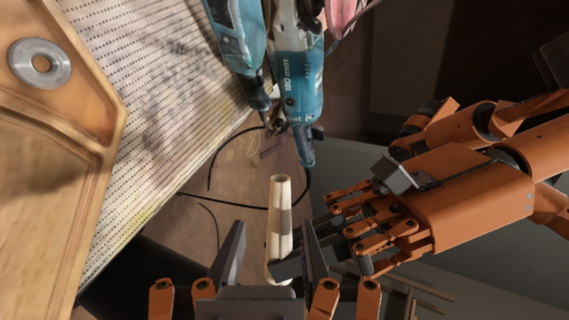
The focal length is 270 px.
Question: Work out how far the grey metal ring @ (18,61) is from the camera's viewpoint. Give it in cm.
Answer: approximately 20.7 centimeters

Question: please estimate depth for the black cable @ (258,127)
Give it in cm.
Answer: approximately 58.4 centimeters

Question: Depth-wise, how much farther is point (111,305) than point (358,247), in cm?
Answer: approximately 23.2 centimeters

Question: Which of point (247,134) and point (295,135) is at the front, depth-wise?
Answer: point (295,135)

